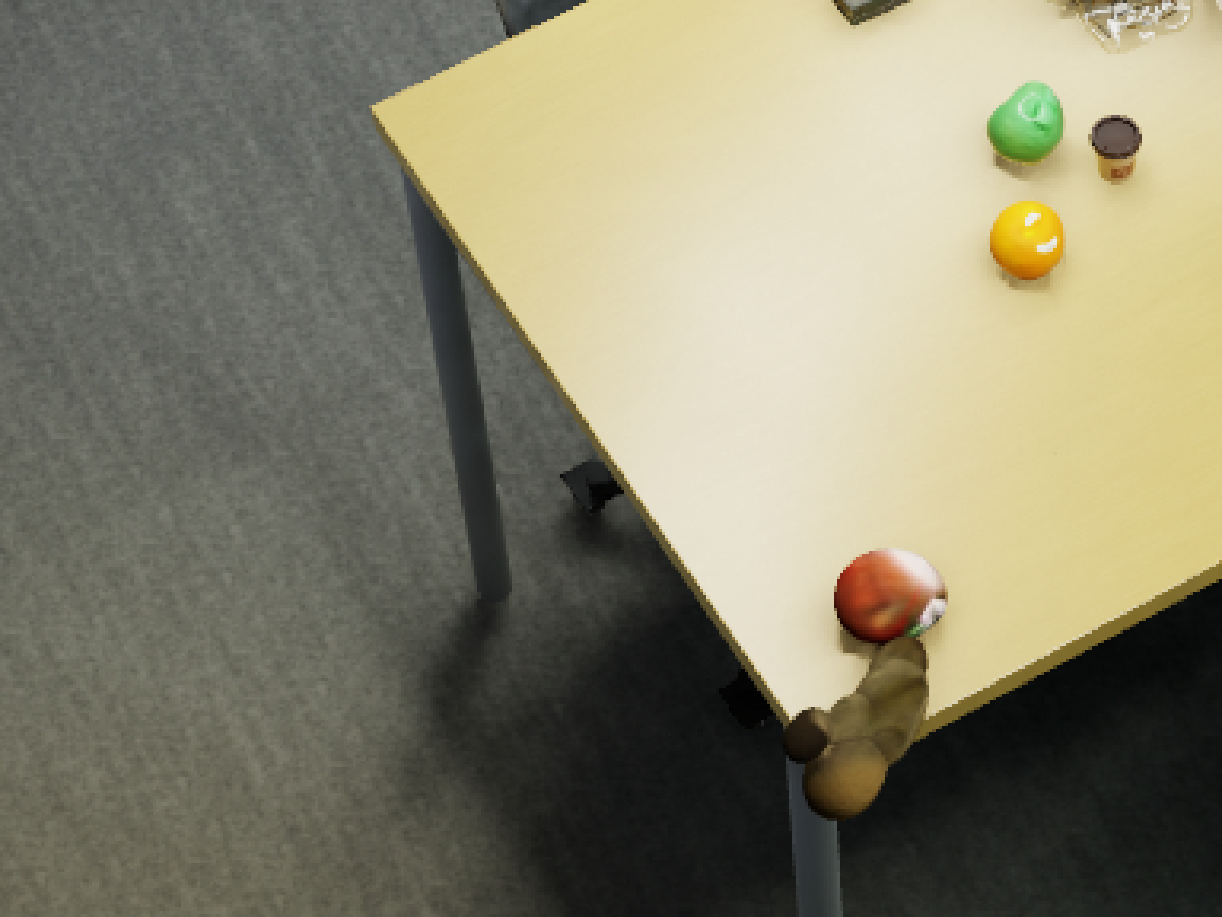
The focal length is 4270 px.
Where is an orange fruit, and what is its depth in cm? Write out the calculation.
Location: (1026, 227)
Opposite edges: (1027, 201), (1027, 279)
Size in pixels = 279 - 201 = 78 px
True size: about 7.6 cm
Distance = focal length * true size / size in pixels = 4270 * 7.6 / 78 = 416.1 cm
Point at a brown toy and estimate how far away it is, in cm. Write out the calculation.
Location: (873, 737)
Opposite edges: (802, 784), (928, 685)
Size in pixels = sqrt((928 - 802)^2 + (784 - 685)^2) = 160 px
True size: about 15.2 cm
Distance = focal length * true size / size in pixels = 4270 * 15.2 / 160 = 405.6 cm
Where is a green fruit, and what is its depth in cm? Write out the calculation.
Location: (1026, 138)
Opposite edges: (999, 155), (1055, 99)
Size in pixels = sqrt((1055 - 999)^2 + (155 - 99)^2) = 79 px
True size: about 7.8 cm
Distance = focal length * true size / size in pixels = 4270 * 7.8 / 79 = 421.6 cm
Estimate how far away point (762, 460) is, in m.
4.106
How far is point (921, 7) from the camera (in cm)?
439.4
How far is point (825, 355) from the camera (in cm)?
416.6
